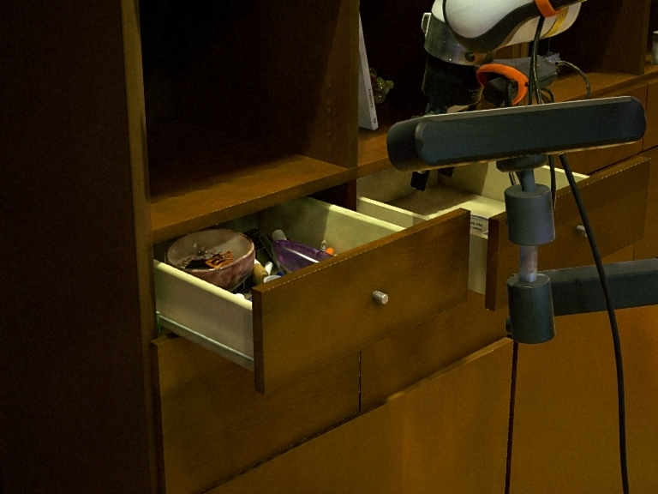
1. How far away from the viewer does pixel 139,66 sit in metres? Just the number.
1.31
2. Estimate the distance that separates pixel 139,66 and pixel 528,486. Answer in metres. Just the number.
1.17
3. I want to know how far pixel 314,102 is from pixel 4,414. Answer in metres. Just the number.
0.62
4. Length of the straight line joining pixel 90,217 and pixel 589,261 in metres? Just the number.
0.67
5. Need depth of pixel 4,414 from the camera. Answer in metres. Just the number.
1.72
6. the depth at pixel 90,217 in metres? Just the number.
1.43
7. I need to know: is pixel 528,486 nearer the camera than pixel 589,261 is?
no
8. Say whether pixel 89,229 is located less than 1 metre from the camera that shot this.
no
